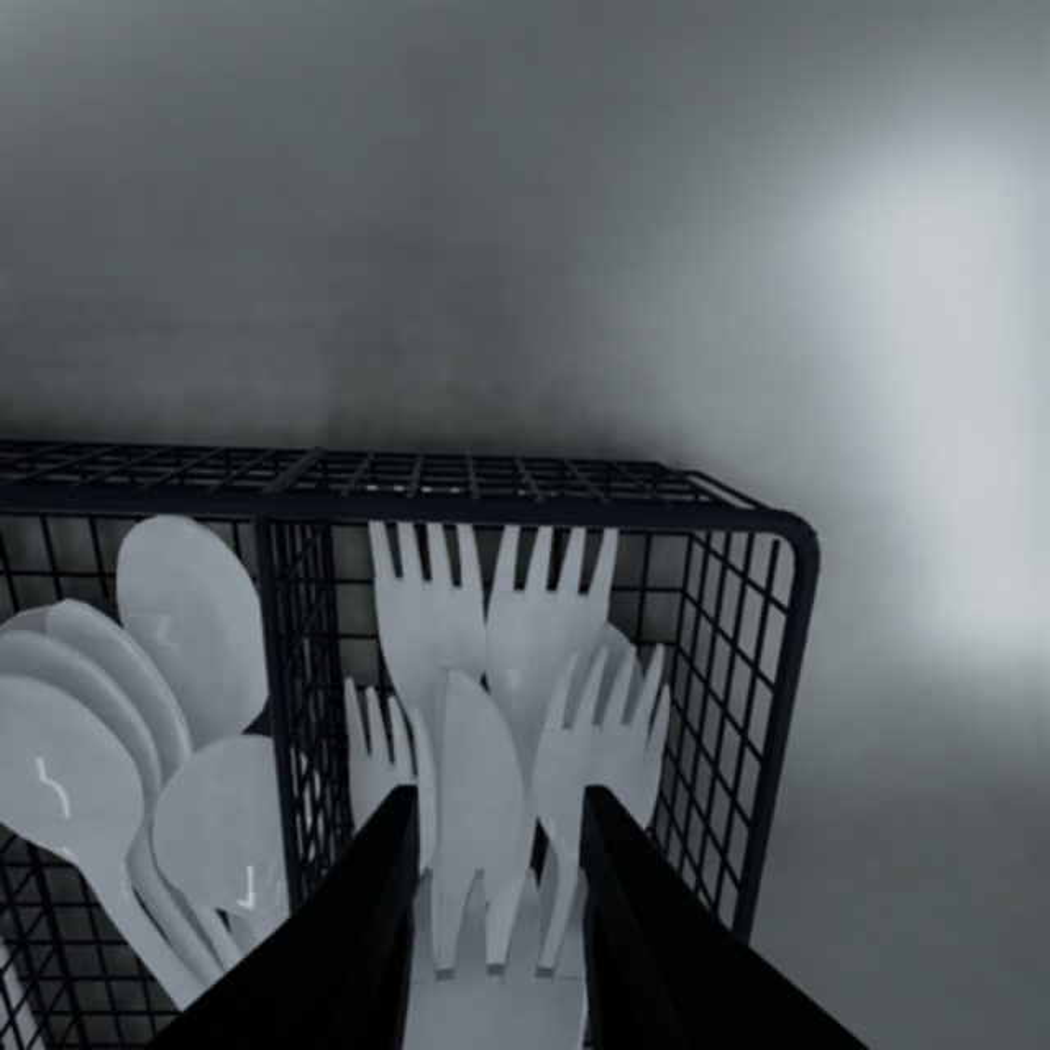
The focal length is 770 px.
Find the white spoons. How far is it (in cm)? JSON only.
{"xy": [59, 804], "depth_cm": 17.0}
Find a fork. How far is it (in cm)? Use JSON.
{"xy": [369, 770], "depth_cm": 19.1}
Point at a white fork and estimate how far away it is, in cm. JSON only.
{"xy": [617, 762], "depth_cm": 18.4}
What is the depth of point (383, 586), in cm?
17.3
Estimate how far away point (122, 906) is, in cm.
17.8
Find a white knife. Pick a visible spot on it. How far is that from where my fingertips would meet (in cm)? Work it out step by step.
Where the fingertips would meet: pixel (500, 820), depth ≈ 10.6 cm
White knife: pixel (474, 758), depth ≈ 17.4 cm
Forward = object depth - fingertip depth = 17.4 - 10.6 = 6.8 cm
Right of the fingertips ≈ -0.8 cm
Down from the fingertips ≈ 1.2 cm
Straight-line distance = √(forward² + right² + down²) = √(6.8² + (-0.8)² + 1.2²) = 7.0 cm
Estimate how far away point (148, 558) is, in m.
0.158
